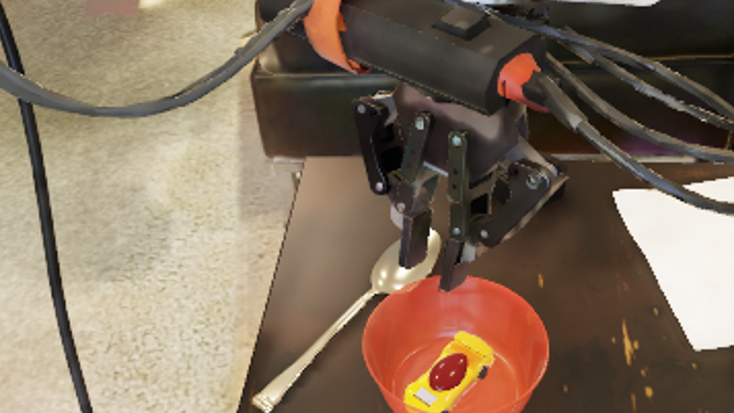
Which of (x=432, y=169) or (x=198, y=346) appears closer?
(x=432, y=169)

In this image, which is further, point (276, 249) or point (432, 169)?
point (276, 249)

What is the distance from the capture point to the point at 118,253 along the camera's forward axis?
133.5cm

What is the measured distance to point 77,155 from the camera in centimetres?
154.0

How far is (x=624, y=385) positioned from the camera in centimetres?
59.5

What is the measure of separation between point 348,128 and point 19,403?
56.8 centimetres

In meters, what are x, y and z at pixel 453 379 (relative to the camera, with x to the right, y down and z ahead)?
(0.057, 0.115, 0.587)

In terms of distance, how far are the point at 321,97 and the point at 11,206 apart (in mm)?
605

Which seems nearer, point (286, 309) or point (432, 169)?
point (432, 169)

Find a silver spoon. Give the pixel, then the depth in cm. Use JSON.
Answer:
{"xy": [389, 276], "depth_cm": 68.6}

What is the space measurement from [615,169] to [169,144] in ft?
3.145

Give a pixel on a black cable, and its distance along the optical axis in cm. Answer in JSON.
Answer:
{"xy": [85, 397], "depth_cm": 53.9}

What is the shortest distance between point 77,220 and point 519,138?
3.539 ft

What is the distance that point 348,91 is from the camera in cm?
117.9

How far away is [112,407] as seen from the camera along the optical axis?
1114 mm

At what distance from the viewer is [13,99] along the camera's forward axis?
66.89 inches

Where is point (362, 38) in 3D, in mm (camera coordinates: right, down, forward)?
(-2, -74, 391)

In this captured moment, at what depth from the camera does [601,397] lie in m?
0.589

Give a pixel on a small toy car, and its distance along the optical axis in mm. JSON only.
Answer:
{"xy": [434, 391], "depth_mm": 585}

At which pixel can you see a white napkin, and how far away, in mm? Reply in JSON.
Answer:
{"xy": [722, 255], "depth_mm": 675}

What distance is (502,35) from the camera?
36.9 cm
